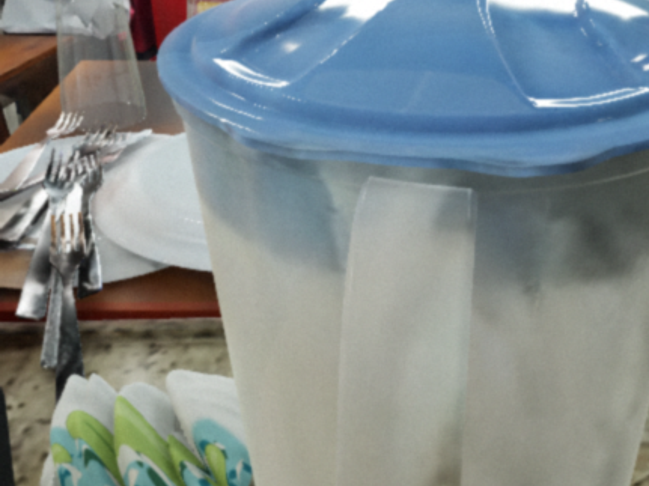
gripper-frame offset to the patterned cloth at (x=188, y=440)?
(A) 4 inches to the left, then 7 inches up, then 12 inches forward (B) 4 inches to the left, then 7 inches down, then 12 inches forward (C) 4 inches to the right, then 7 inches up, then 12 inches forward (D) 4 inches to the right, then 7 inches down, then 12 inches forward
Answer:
(B) 4 inches to the left, then 7 inches down, then 12 inches forward
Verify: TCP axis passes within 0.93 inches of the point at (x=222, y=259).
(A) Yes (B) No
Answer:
(B) No
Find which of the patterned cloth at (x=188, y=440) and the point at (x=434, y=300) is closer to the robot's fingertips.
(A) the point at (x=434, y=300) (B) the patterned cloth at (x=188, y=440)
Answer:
(A) the point at (x=434, y=300)
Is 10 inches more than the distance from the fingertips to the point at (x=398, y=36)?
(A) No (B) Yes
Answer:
(B) Yes
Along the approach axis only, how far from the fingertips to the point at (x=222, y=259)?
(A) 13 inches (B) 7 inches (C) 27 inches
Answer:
(B) 7 inches
